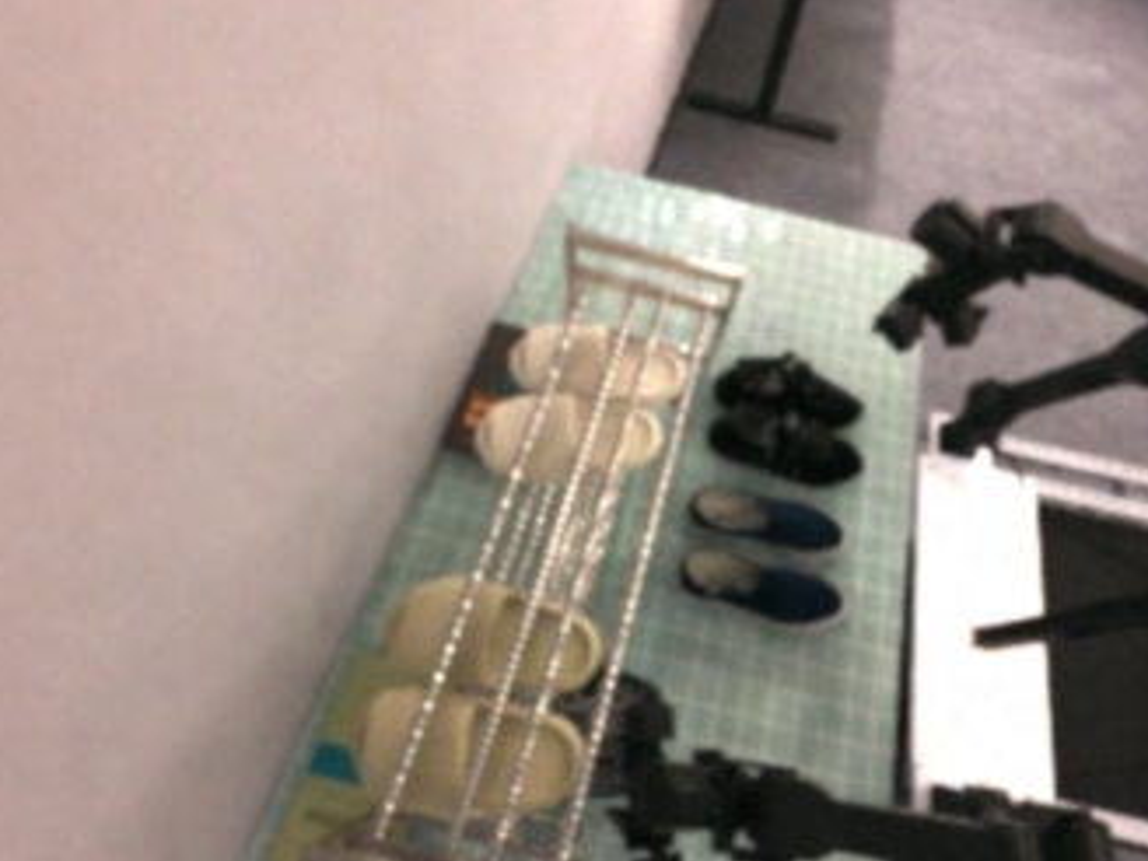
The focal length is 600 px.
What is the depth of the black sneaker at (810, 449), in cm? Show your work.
Real span ≈ 26.8 cm
Edge pixels: (718, 417), (864, 469)
Apparent span = √((864 − 718)² + (469 − 417)²) = 155 px
Depth = focal length × real span / apparent span = 600 × 26.8 / 155 = 103.7 cm
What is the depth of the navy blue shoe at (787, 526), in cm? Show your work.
Real span ≈ 26.6 cm
Edge pixels: (686, 501), (846, 541)
Apparent span = √((846 − 686)² + (541 − 501)²) = 165 px
Depth = focal length × real span / apparent span = 600 × 26.6 / 165 = 96.7 cm
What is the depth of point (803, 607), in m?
0.90
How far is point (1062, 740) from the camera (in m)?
0.94
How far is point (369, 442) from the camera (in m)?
0.78
